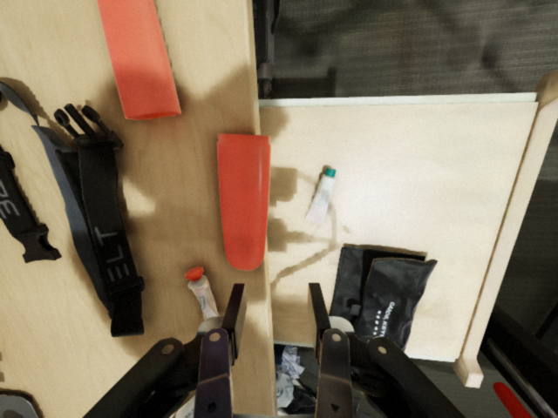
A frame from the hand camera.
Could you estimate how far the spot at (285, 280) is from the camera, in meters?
roughly 0.301 meters
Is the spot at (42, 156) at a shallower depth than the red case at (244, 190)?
no
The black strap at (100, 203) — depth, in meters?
roughly 0.188 meters
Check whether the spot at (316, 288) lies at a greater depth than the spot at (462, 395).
no
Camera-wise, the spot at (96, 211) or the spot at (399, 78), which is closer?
the spot at (96, 211)
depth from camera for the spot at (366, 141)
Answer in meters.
roughly 0.238 meters
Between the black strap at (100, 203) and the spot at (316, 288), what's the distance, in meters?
roughly 0.195 meters
